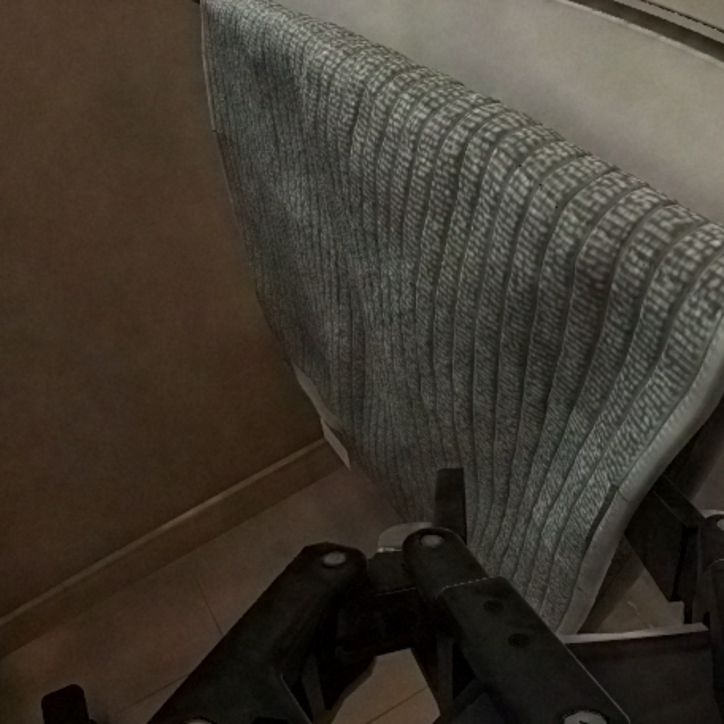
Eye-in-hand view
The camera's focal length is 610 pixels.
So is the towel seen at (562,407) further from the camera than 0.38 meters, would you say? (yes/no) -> No.
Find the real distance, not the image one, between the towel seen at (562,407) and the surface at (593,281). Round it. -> roughly 0.05 meters
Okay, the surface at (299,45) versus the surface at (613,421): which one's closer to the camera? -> The surface at (613,421), it seems.
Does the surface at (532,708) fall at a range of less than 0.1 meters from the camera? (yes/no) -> Yes.
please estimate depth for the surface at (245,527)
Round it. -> 0.97 meters from the camera.
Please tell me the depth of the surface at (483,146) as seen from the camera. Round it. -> 0.15 meters.
